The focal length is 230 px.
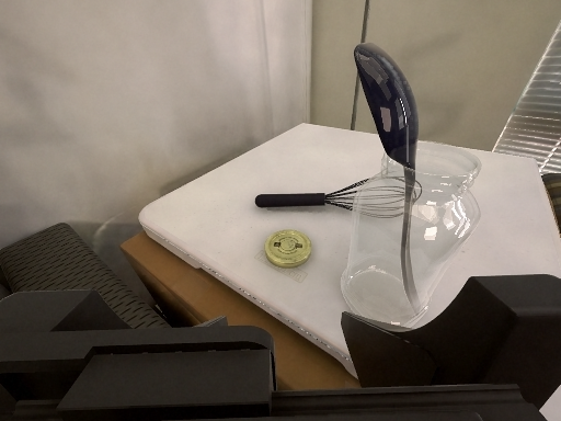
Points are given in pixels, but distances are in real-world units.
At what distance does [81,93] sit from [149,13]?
0.235m

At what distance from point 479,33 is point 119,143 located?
3.571 feet

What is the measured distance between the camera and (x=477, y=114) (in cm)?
82.9

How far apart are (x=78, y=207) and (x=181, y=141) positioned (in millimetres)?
297

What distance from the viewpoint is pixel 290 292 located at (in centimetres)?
27.8

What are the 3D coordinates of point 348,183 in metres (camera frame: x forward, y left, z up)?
(0.469, -0.137, 0.054)

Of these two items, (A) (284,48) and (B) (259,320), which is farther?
(A) (284,48)

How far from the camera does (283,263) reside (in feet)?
0.985

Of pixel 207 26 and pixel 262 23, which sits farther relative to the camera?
pixel 262 23

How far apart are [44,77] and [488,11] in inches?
44.79

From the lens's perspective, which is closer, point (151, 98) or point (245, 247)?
point (245, 247)

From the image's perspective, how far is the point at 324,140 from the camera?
66.1 cm

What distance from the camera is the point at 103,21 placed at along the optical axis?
0.464 metres

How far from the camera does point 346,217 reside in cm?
38.4

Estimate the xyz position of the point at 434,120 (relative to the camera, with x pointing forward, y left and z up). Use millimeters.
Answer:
(910, -598, 351)

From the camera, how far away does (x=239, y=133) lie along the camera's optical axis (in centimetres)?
85.2

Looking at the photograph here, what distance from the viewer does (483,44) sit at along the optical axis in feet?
2.416
